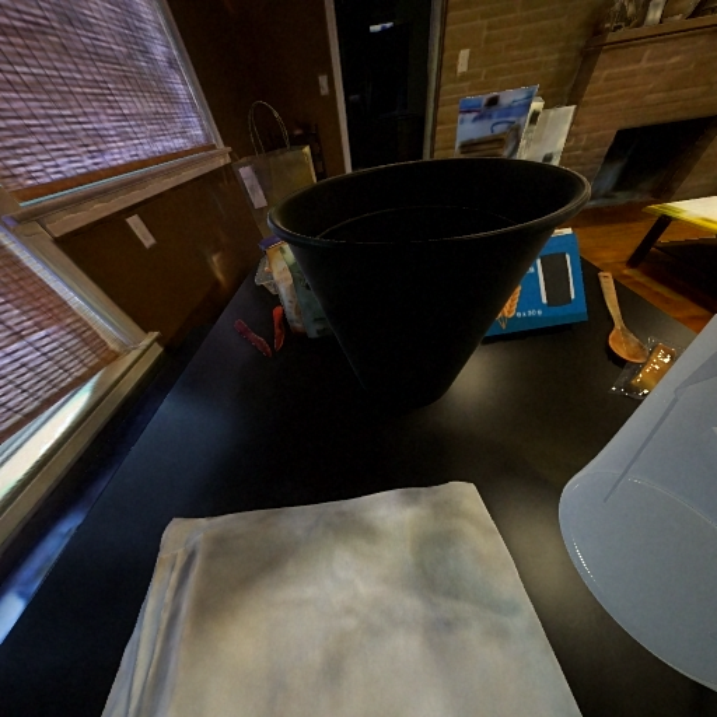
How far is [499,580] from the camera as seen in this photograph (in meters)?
0.21

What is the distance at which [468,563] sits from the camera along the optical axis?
22.2 centimetres

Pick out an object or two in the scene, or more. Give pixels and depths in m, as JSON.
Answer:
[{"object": "black bin", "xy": [376, 284], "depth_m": 0.175}, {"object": "wooden spoon", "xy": [629, 347], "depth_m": 0.396}, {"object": "brown paper bag", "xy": [282, 168], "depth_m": 0.668}]

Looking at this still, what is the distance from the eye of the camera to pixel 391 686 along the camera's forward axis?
0.591 ft

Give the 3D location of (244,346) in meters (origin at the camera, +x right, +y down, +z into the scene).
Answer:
(-0.253, -0.026, 0.527)

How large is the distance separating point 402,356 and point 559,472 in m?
0.25

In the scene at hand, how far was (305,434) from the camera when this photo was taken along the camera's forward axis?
363 millimetres

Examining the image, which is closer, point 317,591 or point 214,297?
point 317,591

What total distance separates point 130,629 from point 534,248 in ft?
1.65

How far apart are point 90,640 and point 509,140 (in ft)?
3.71

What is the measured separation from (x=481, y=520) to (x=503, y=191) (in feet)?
1.21

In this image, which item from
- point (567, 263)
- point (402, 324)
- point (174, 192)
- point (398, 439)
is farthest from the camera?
point (174, 192)

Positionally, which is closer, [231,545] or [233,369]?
[231,545]

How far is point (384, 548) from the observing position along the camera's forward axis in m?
0.23

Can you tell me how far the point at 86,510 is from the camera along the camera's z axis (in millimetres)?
628

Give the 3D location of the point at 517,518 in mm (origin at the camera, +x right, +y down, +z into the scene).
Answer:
(176, 178, 263)

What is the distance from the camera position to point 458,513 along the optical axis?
0.25 meters

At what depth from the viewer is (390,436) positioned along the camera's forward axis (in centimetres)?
34.6
